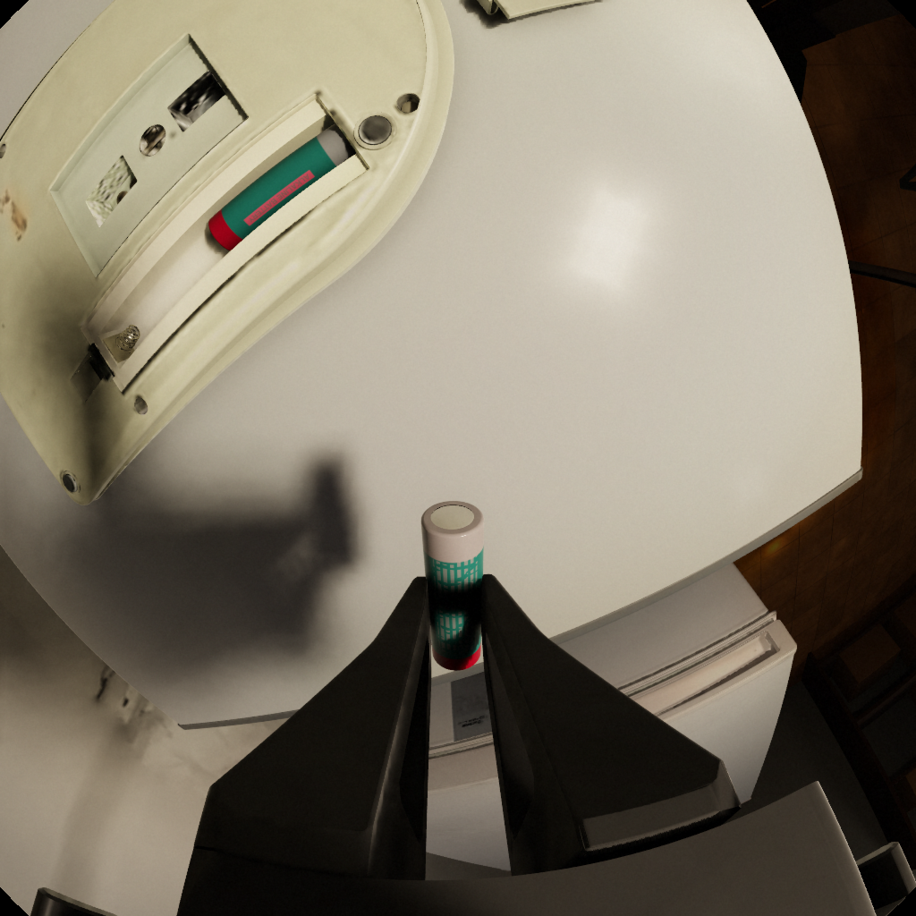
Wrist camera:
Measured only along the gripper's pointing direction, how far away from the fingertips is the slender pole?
Approximately 9.8 cm

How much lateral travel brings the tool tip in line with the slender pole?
Right by 28.1 cm

